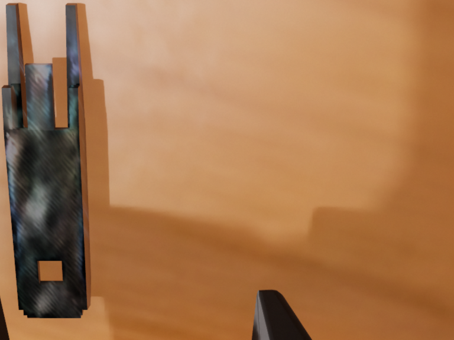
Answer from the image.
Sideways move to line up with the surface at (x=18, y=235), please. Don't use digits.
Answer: Two centimetres left.
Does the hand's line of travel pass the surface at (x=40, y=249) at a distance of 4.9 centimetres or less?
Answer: Yes.
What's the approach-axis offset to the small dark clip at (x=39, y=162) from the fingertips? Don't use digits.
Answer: Three centimetres.
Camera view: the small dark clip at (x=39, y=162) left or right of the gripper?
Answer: Left.
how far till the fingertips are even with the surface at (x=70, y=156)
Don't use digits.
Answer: Three centimetres.
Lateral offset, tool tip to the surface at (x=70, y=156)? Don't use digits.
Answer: One centimetre left.
